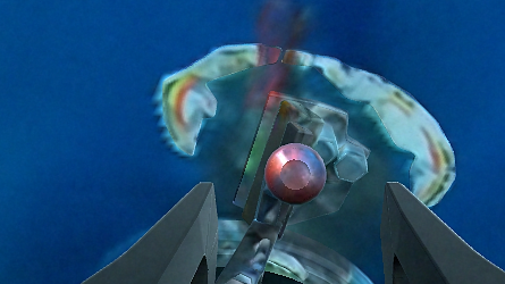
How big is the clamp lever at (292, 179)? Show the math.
Physical size ≈ 1.3 cm
Edge pixels: (285, 203), (305, 145)
Size in pixels = √((305 - 285)² + (203 - 145)²) = 61 px
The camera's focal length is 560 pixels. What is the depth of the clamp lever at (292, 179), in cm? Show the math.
Depth = focal length · physical size / size in pixels = 560 · 1.3 / 61 = 11.9 cm
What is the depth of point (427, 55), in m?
0.190
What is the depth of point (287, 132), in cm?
18.8
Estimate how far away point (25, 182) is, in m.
0.244
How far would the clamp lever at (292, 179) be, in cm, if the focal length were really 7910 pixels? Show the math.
Depth = focal length · physical size / size in pixels = 7910 · 1.3 / 61 = 168.6 cm
